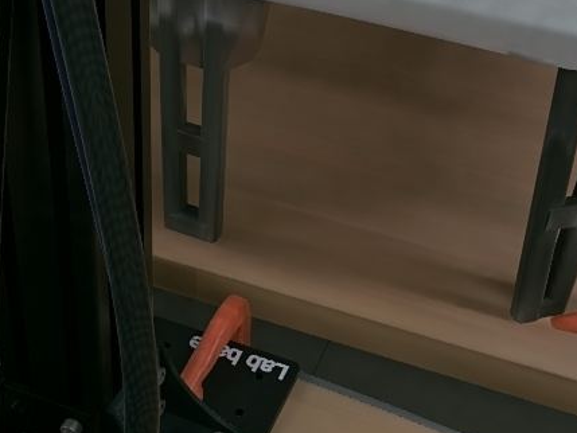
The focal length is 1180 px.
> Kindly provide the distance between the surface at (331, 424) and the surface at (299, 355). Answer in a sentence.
The distance of the surface at (331, 424) from the surface at (299, 355) is about 41.9 inches.
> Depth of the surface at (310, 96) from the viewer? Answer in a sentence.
Along the camera's viewing axis, the surface at (310, 96) is 37.2 inches out.
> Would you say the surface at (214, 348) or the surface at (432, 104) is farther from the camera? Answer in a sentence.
When the surface at (214, 348) and the surface at (432, 104) are compared by camera distance, the farther is the surface at (432, 104).
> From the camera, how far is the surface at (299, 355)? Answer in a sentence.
From the lens, the surface at (299, 355) is about 68.4 inches away.
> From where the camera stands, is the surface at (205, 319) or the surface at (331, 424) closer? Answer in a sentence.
Comparing how far the surface at (205, 319) and the surface at (331, 424) are from the camera, the nearer is the surface at (331, 424).
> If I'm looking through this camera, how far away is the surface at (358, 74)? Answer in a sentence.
Seen from the camera, the surface at (358, 74) lies at a depth of 38.3 inches.
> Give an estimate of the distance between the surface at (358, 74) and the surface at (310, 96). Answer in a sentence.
The surface at (358, 74) and the surface at (310, 96) sit about 2.1 inches from each other.
